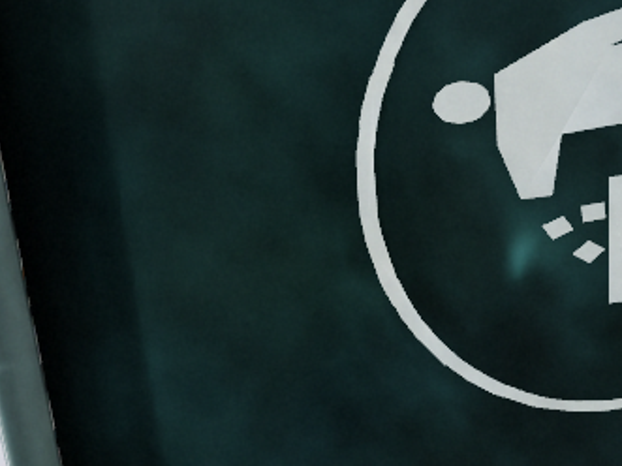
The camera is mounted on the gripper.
[request] What distance is the spot at (264,237) from the camera at? [cm] Return JSON.
[reply] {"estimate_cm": 23.4}
[request] Give the 3D distance separating the spot at (553,147) and the spot at (506,66). [cm] Return JSON.
[reply] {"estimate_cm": 2.2}
[request] distance camera the spot at (506,66)
[cm] Return JSON.
[reply] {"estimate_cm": 23.6}
[request] Where along the depth axis is the spot at (470,190), counting from the camera? [cm] Return JSON.
[reply] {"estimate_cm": 23.9}
[request] Give the depth of the spot at (451,440) relative to the camera. [cm] Return JSON.
[reply] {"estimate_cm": 25.4}
[request] For this image, is the spot at (64,388) less than 10cm away from the camera? Return JSON.
[reply] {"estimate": false}
